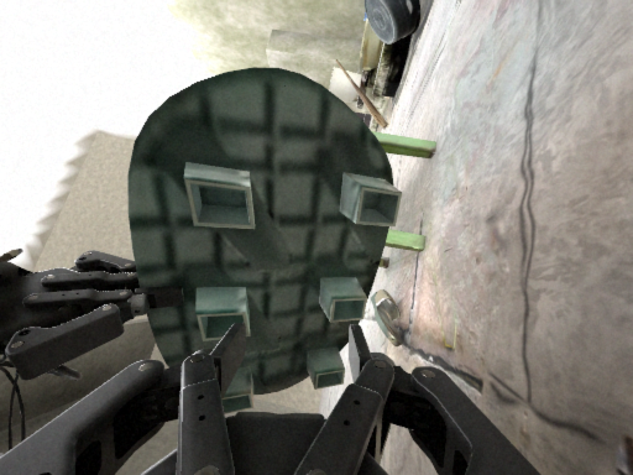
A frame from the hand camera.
Question: What is the distance between the camera and the green oval board at (x=242, y=181)? I need it in mm.
Answer: Around 185 mm.

Question: Report the point-to-point distance between the point at (x=538, y=240) and the point at (x=555, y=81). I need it in mm.
Answer: Around 206 mm.

Question: Find the distance between the point at (x=555, y=81) and the camera. I need it in mm.
Answer: Around 312 mm.

Question: Which is the closer of the two, the point at (x=187, y=290) or the green stool at (x=414, y=144)?
Answer: The point at (x=187, y=290).

Question: So is the grey sandal at (x=382, y=307) further from the camera than 1000 mm, would you say?
Answer: No.

